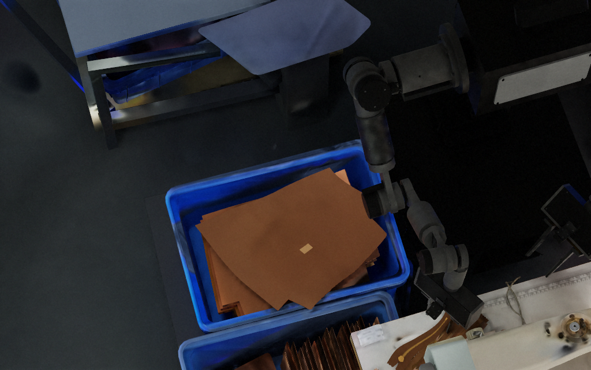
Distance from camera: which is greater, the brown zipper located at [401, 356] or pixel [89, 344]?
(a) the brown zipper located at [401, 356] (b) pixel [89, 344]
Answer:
b
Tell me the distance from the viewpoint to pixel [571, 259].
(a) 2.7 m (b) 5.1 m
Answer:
b
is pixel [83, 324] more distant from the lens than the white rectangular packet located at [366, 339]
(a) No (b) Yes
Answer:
b
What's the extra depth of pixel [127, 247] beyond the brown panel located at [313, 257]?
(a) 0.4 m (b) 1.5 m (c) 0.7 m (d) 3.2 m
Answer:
c
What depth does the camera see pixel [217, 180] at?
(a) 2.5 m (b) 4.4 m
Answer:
b
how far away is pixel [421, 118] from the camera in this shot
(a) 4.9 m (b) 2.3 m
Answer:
a
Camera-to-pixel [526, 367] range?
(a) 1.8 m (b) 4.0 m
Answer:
b
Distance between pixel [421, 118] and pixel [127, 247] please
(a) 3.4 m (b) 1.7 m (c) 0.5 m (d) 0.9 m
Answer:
d
